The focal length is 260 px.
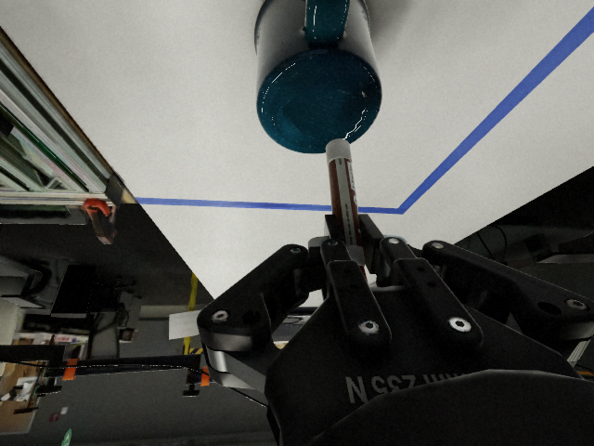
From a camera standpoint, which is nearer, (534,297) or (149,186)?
(534,297)

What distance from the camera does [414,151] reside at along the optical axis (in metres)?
0.385

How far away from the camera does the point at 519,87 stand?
29.5 centimetres

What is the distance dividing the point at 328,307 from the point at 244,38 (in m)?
0.251

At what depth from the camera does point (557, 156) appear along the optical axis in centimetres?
40.7

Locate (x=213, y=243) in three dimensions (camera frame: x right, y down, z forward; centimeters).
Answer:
(-21.1, 5.3, 67.2)

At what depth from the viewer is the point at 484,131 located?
35.3cm

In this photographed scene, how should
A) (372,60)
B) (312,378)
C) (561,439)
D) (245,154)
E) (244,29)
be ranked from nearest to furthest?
(561,439) < (312,378) < (372,60) < (244,29) < (245,154)

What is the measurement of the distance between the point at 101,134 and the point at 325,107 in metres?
0.300

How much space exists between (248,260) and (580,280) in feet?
4.808

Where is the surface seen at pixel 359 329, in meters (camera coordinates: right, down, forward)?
(0.017, 0.029, 0.073)

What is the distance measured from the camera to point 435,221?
1.975ft

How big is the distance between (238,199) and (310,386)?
1.446ft

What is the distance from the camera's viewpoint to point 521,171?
438 millimetres

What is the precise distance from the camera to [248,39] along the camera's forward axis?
23.9 centimetres

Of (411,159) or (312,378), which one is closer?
(312,378)

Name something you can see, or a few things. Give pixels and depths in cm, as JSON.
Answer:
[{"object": "red brown marker", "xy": [339, 152], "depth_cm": 18.3}]

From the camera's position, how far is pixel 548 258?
1028 mm
